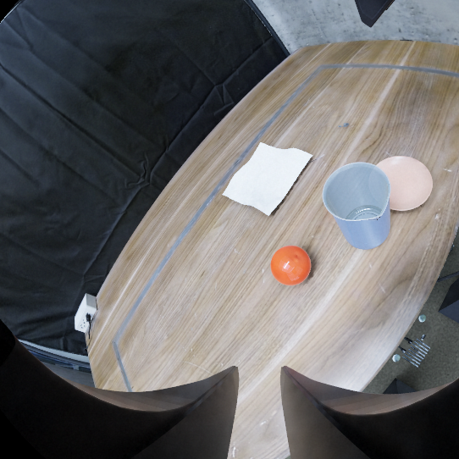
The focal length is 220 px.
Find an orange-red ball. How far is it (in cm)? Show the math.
Position in the image: (293, 260)
Endpoints: (270, 265), (310, 265)
Span in pixels = 310 - 270 = 40 px
Actual span ~ 5.2 cm
Depth = focal length * actual span / span in pixels = 220 * 5.2 / 40 = 28.6 cm
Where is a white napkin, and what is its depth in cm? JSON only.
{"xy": [266, 193], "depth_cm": 41.0}
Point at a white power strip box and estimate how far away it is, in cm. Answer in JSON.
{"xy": [83, 310], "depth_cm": 55.1}
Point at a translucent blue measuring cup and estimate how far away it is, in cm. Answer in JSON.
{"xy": [350, 201], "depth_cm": 29.1}
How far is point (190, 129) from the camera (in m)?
0.687
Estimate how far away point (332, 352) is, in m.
0.231
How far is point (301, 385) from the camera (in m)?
0.050
